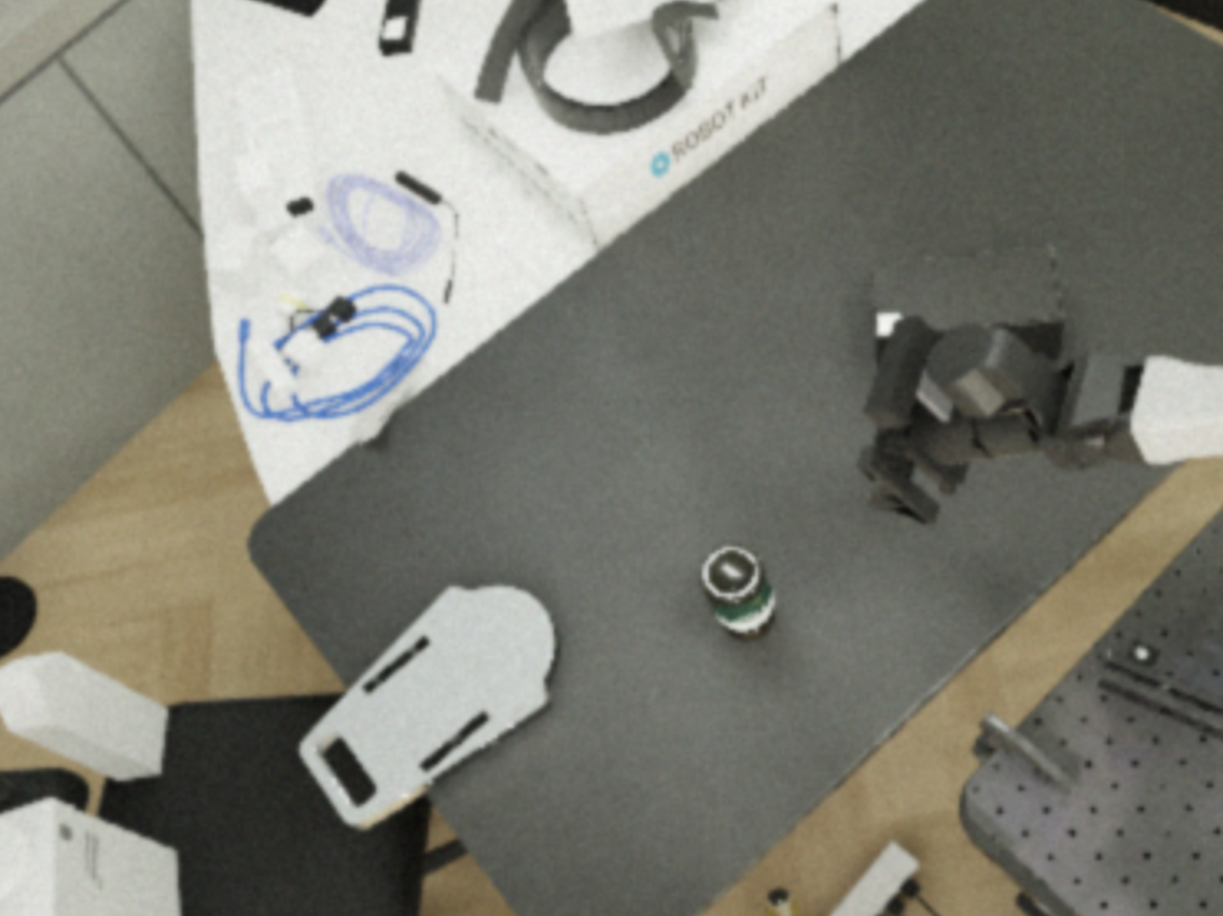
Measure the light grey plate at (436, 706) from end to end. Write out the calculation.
Real size ~ 28.5 cm
Edges: (313, 771), (550, 616)
Apparent size = sqrt((550 - 313)**2 + (771 - 616)**2) = 283 px
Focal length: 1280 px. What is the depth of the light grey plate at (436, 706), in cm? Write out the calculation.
Distance from the camera = focal length * real size / apparent size = 1280 * 28.5 / 283 = 128.9 cm
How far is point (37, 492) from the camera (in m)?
2.408
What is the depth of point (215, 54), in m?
1.924
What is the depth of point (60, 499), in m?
2.457
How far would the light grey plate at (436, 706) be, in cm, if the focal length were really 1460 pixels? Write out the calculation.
Distance from the camera = focal length * real size / apparent size = 1460 * 28.5 / 283 = 147.0 cm
